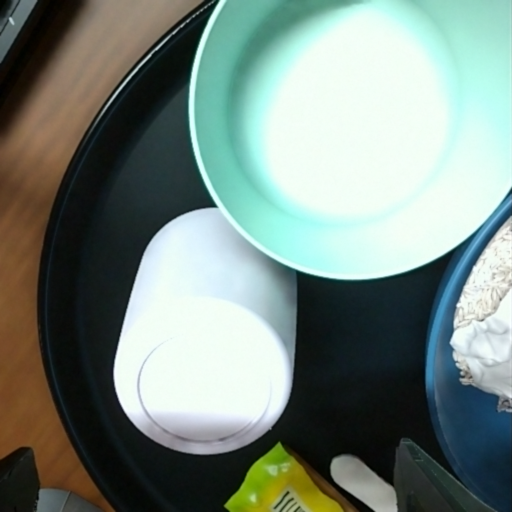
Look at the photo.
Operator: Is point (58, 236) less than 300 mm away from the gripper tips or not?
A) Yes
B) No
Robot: A) Yes
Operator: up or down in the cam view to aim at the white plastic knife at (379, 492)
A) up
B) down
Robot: B) down
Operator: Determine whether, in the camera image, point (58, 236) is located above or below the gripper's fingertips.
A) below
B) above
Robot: B) above
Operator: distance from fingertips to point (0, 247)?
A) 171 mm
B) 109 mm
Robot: A) 171 mm
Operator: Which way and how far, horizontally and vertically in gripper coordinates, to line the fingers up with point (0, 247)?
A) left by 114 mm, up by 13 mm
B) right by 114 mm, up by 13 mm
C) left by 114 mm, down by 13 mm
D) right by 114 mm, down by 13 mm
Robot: A) left by 114 mm, up by 13 mm
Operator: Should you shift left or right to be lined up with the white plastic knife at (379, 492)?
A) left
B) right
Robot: B) right
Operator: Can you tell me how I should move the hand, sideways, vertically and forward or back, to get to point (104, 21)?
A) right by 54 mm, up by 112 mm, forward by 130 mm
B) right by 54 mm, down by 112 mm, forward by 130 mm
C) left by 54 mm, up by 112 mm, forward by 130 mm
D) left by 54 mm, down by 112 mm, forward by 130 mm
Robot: C) left by 54 mm, up by 112 mm, forward by 130 mm
